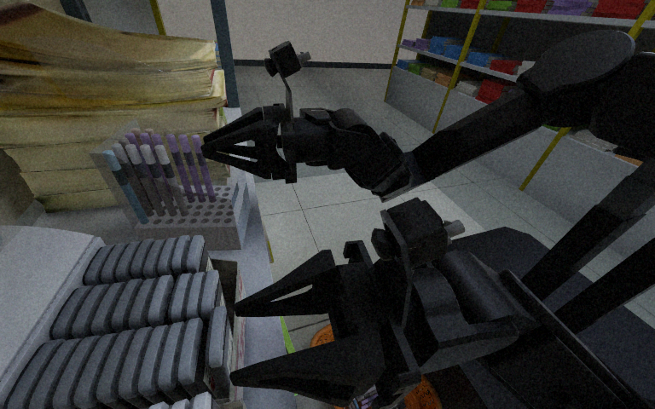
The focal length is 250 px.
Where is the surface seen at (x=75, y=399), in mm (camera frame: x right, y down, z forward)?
(-120, 92, 117)

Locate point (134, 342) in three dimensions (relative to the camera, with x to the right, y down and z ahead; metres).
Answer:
(-0.106, 0.076, 0.135)

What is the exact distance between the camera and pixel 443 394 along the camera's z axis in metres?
0.641

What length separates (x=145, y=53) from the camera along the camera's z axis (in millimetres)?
352

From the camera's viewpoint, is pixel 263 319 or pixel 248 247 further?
pixel 248 247

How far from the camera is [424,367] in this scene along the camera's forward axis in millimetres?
170

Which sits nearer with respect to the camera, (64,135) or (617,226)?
(64,135)

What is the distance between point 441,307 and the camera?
163 millimetres

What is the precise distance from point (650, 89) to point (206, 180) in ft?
1.998

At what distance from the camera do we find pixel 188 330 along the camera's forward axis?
14.2 centimetres

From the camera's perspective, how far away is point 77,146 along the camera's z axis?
12.62 inches

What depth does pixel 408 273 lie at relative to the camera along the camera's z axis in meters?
0.131

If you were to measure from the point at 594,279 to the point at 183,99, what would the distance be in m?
1.668

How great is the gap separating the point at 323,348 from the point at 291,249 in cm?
98.0

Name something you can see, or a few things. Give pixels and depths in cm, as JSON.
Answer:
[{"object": "purple cylinder", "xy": [198, 144], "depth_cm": 28.3}]

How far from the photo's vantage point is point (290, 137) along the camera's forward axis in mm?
256

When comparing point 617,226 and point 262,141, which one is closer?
point 262,141

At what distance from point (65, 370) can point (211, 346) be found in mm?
68
